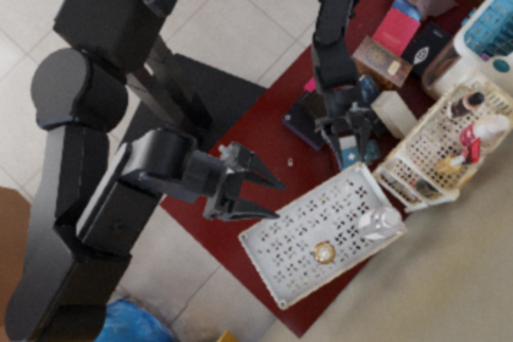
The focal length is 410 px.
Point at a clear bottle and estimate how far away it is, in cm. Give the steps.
Location: (369, 227)
Opposite edges: (375, 209), (384, 236)
Span in the image = sqrt((384 - 375)^2 + (236 - 209)^2) = 28 px
Real span: about 5.7 cm
Depth = focal length * real span / span in the image = 410 * 5.7 / 28 = 83.5 cm
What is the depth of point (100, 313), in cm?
62.5
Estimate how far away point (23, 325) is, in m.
0.56
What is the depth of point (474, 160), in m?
0.85
